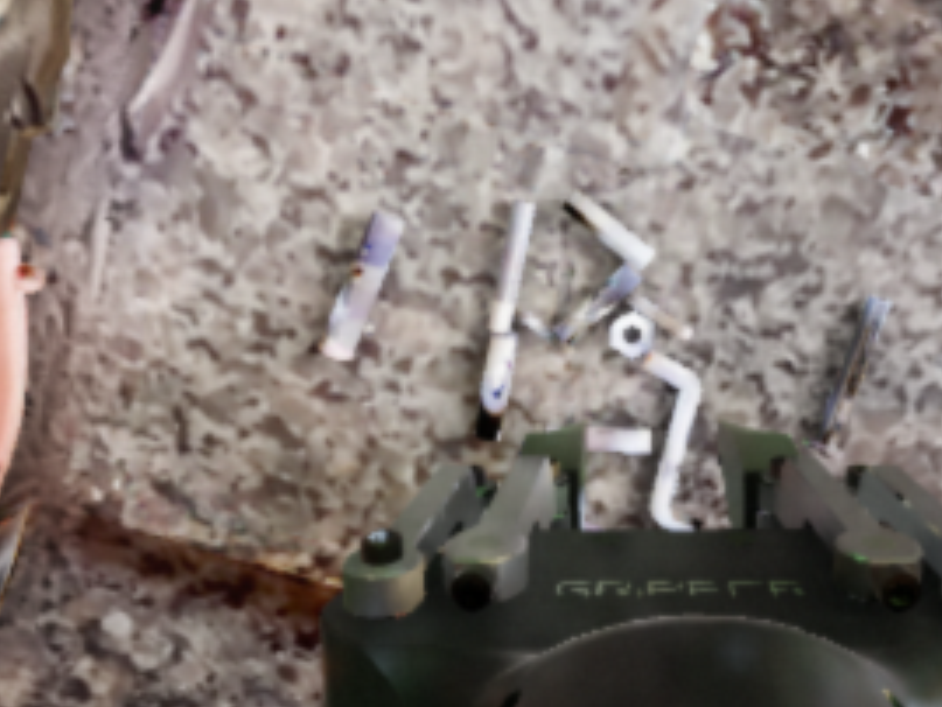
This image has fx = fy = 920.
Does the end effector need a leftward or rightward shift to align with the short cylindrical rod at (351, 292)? left
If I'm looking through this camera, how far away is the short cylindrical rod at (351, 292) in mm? about 265 mm
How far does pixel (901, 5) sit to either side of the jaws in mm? 73 mm to the right
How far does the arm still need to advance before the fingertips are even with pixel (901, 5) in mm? about 46 mm
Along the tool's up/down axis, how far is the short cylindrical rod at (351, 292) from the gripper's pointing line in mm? 29 mm up
